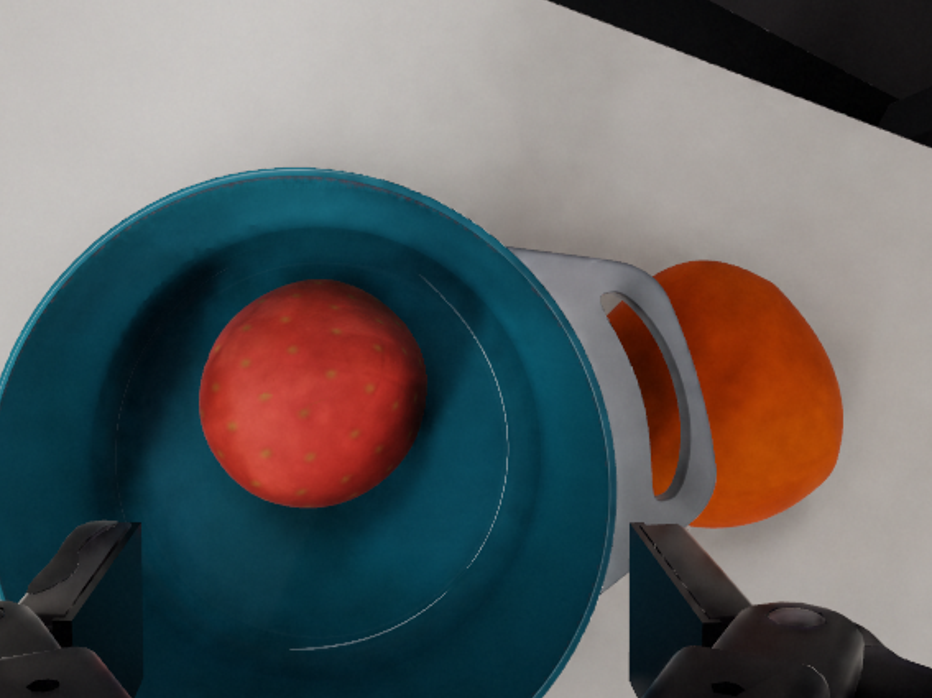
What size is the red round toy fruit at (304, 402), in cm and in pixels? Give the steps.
Actual size ≈ 5.0 cm
Endpoints: (231, 476), (394, 313)
Size in the image = √((394 − 231)² + (476 − 313)²) = 231 px
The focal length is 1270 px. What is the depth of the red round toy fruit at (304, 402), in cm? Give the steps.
Depth = focal length × actual size / size in the image = 1270 × 5.0 / 231 = 27.5 cm
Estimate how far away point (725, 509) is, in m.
0.271
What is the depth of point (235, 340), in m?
0.271
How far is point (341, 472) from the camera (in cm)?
26.3
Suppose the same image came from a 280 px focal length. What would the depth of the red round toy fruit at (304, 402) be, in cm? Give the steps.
Depth = focal length × actual size / size in the image = 280 × 5.0 / 231 = 6.1 cm
